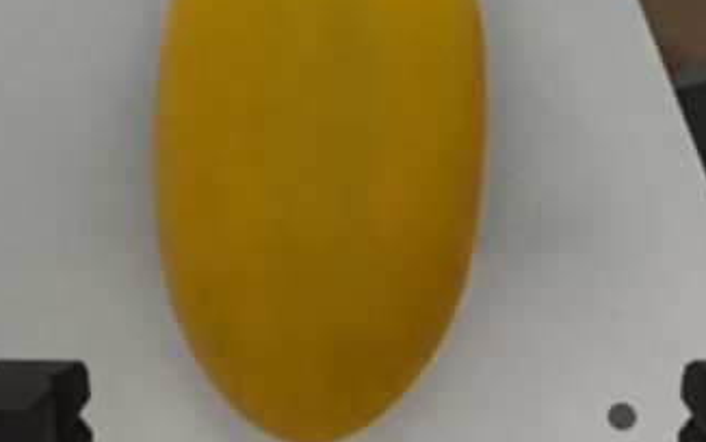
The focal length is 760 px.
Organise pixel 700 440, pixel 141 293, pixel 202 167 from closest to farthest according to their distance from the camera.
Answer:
pixel 700 440, pixel 202 167, pixel 141 293

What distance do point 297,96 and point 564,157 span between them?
7.5 centimetres

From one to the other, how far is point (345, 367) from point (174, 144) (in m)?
0.045

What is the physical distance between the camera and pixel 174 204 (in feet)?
0.404

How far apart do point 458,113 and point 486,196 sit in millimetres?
49

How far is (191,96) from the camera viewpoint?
0.391ft

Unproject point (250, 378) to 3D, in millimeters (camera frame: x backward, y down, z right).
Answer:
(-123, 25, -16)

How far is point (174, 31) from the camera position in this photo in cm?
12.4

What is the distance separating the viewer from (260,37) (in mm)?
114

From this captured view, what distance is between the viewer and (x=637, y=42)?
16.0 centimetres

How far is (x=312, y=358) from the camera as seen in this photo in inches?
4.69

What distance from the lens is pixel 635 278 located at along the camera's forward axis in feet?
0.538

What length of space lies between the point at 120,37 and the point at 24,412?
116 mm

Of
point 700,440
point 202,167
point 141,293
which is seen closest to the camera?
point 700,440

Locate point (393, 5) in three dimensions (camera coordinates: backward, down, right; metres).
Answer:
(-0.114, -0.033, 0.006)

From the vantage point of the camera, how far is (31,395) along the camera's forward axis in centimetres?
8.4

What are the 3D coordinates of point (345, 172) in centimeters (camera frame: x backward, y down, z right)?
(-11.3, -0.7, -0.1)

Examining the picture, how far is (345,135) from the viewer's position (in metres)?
0.112

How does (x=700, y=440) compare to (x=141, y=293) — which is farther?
(x=141, y=293)

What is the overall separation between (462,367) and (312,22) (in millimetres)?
91

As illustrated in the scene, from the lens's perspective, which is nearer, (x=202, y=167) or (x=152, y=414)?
(x=202, y=167)
